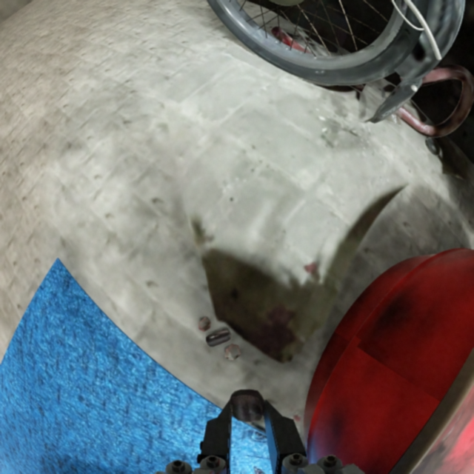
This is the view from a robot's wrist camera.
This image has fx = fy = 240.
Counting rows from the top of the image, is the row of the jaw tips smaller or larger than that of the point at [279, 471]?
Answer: smaller
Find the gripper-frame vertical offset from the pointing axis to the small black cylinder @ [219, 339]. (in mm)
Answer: down 27 mm
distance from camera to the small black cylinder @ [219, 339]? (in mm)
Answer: 346 mm
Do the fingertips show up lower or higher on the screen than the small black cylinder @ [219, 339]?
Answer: lower
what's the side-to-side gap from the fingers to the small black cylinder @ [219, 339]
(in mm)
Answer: left 34 mm
